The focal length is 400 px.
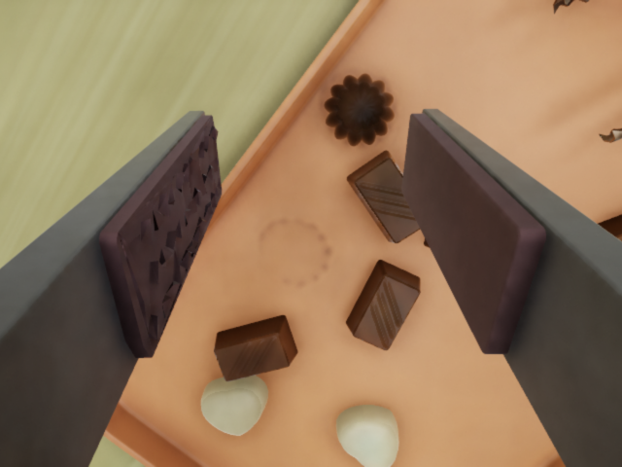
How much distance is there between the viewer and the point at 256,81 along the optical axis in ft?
0.586

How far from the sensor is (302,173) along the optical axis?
0.184 meters

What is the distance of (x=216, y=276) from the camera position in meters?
0.197

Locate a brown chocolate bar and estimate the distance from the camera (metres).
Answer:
(386, 319), 0.180 metres

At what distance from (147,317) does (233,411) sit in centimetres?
16.4

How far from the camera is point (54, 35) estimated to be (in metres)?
0.179

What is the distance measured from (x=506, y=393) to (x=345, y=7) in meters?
0.195

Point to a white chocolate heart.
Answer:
(228, 413)

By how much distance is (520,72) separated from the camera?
6.67 inches

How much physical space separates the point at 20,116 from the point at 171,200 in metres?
0.178

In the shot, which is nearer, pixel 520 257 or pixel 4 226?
pixel 520 257

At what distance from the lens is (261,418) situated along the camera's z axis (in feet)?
0.698

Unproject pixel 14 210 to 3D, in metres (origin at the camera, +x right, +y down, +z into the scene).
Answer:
(-0.146, -0.011, 0.198)

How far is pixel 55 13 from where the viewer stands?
17.7 cm

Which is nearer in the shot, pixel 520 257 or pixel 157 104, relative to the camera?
pixel 520 257

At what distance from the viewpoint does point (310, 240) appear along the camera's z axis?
190mm

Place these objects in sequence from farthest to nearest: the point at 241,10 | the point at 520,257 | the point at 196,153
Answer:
the point at 241,10 → the point at 196,153 → the point at 520,257

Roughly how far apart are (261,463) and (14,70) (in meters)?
0.229

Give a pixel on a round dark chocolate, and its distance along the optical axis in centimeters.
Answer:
(370, 107), 15.7 centimeters

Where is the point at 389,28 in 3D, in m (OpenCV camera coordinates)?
(0.033, -0.085, 0.169)
